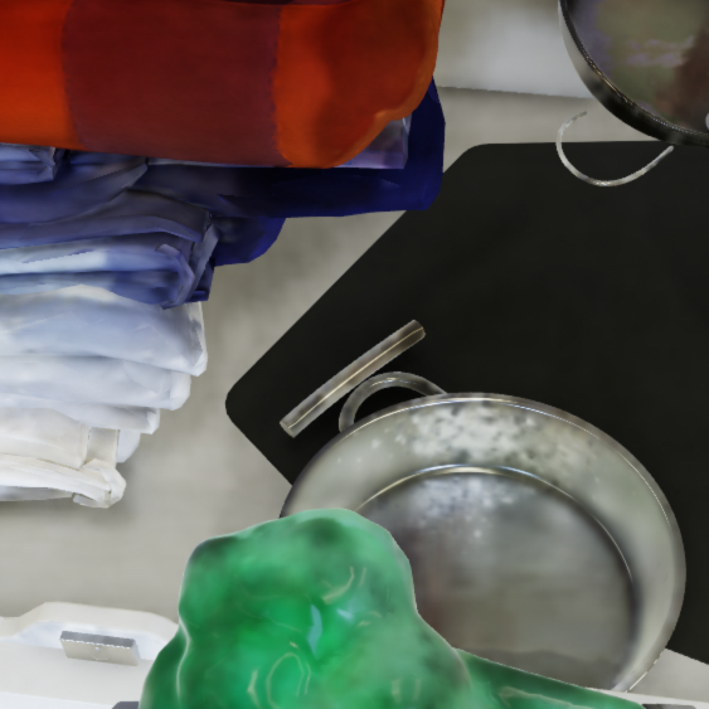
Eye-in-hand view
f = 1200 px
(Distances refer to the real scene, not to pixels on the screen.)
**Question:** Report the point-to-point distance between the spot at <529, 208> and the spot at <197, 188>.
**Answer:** Roughly 16.4 cm.

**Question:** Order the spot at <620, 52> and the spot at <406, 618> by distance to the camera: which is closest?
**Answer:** The spot at <406, 618>.

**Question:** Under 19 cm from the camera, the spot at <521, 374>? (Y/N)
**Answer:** N.

